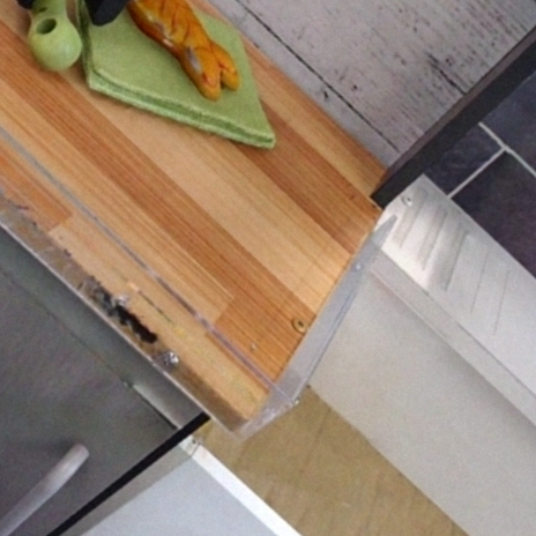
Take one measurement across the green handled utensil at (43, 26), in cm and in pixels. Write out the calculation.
True span ≈ 1.9 cm
Edge pixels: (29, 32), (68, 17)
Span in the image = √((68 - 29)² + (32 - 17)²) = 42 px
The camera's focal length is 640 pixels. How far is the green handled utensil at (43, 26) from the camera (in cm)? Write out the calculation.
Depth = focal length × true span / span in the image = 640 × 1.9 / 42 = 29.0 cm
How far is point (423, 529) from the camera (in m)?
0.44
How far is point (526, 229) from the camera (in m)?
0.43
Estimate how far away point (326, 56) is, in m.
0.40
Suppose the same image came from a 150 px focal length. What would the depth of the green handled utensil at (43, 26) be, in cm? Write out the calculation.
Depth = focal length × true span / span in the image = 150 × 1.9 / 42 = 6.8 cm
